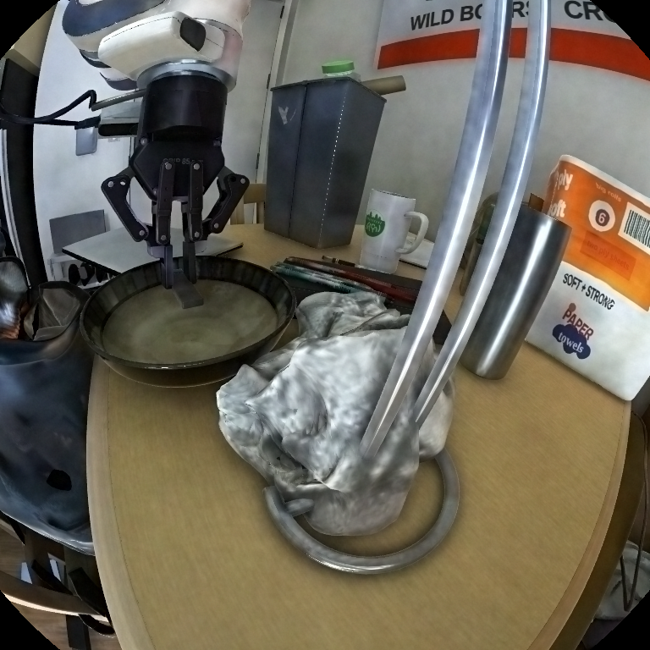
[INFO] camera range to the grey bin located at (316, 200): 54.1 centimetres
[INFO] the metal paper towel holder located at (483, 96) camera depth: 5.4 centimetres
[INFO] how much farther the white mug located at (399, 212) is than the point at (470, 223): 38.0 centimetres
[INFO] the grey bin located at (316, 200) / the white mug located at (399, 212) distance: 17.6 centimetres
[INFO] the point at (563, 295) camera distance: 32.5 centimetres
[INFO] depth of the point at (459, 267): 67.5 centimetres
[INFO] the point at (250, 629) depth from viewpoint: 8.2 centimetres
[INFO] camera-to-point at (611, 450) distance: 19.4 centimetres
